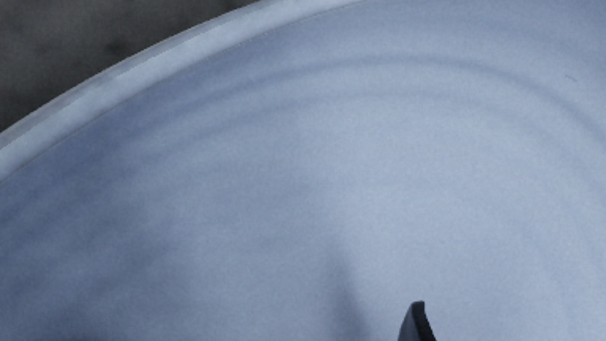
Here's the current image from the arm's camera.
The depth of the spot at pixel column 453, row 164 is 14.7 cm.
Measured in 3D, the distance from the spot at pixel column 453, row 164 to the spot at pixel column 168, row 199 is 5.2 cm.
The image puts the spot at pixel column 381, row 273 at a depth of 14.9 cm.
The camera depth at the spot at pixel column 317, row 147 is 12.9 cm.
